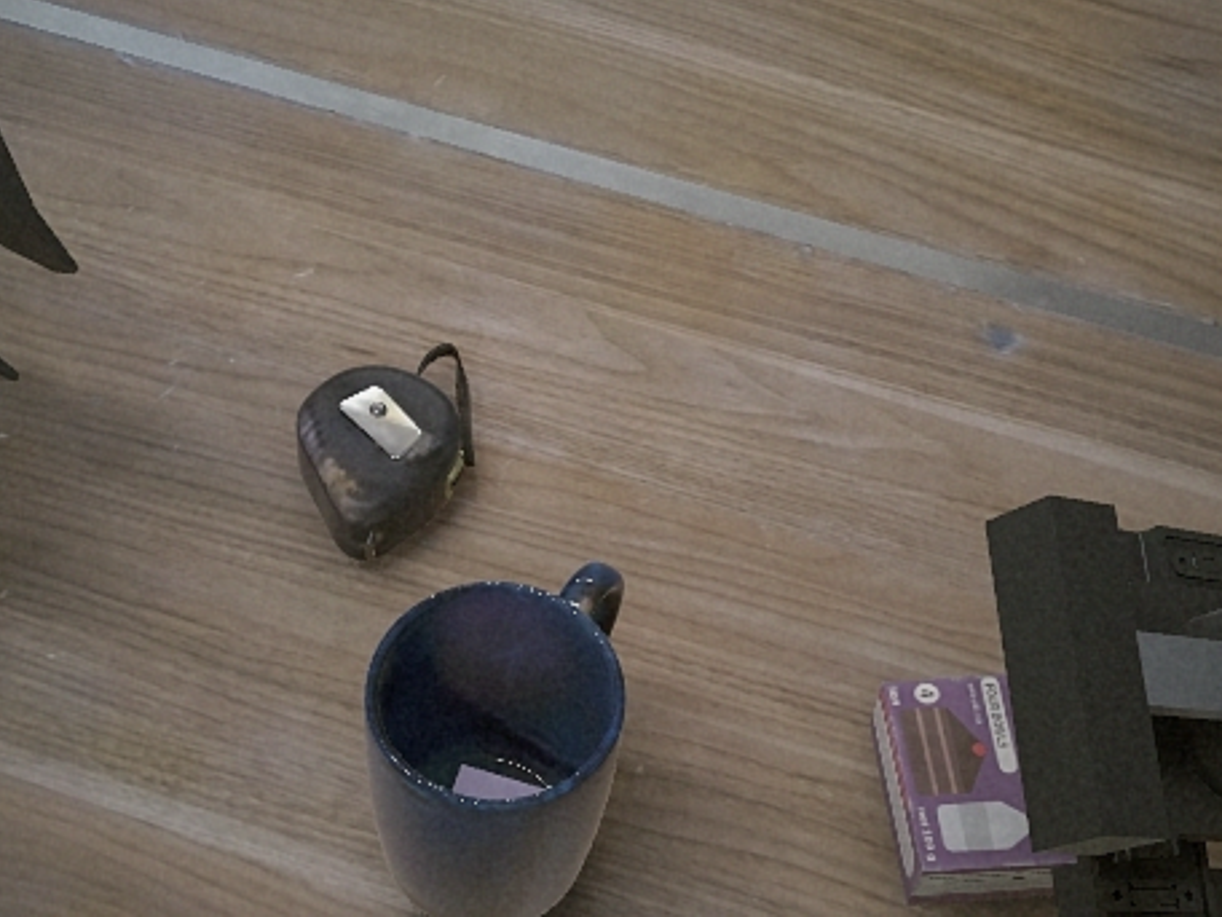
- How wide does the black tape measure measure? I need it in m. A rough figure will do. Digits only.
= 0.07
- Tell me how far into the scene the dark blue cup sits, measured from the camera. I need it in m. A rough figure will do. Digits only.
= 0.71
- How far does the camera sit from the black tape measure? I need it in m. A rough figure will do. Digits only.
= 0.76
